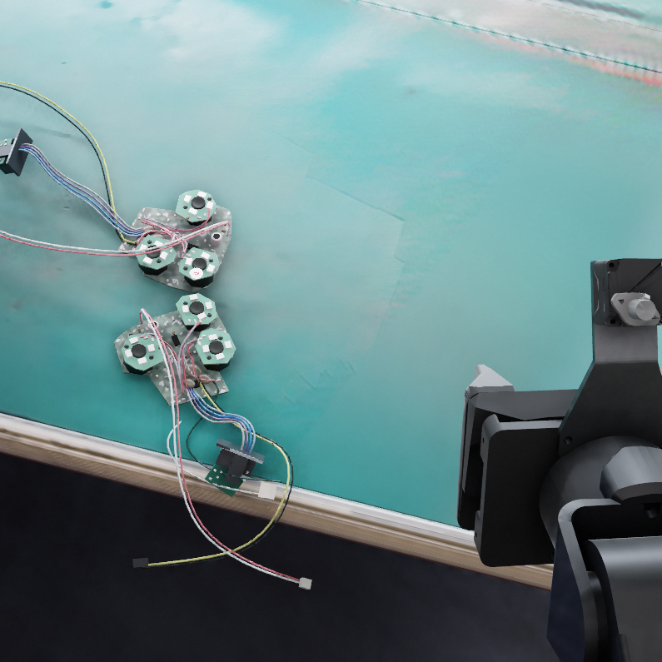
Q1. Work out how far the spot at (475, 420) is from the camera's viewpoint. [m]
A1. About 0.630 m.

Q2. Work out how far the spot at (640, 430) is from the camera's viewpoint. [m]
A2. About 0.616 m.

Q3. Work out how far the spot at (609, 649) is from the camera's viewpoint. [m]
A3. About 0.538 m.

Q4. Work out how far the spot at (623, 420) is from the camera's viewpoint. [m]
A4. About 0.613 m.

Q5. Work out how far the spot at (629, 409) is from the camera's viewpoint. [m]
A5. About 0.611 m.

Q6. Work out how far the spot at (612, 291) is from the camera's viewpoint. [m]
A6. About 0.579 m.

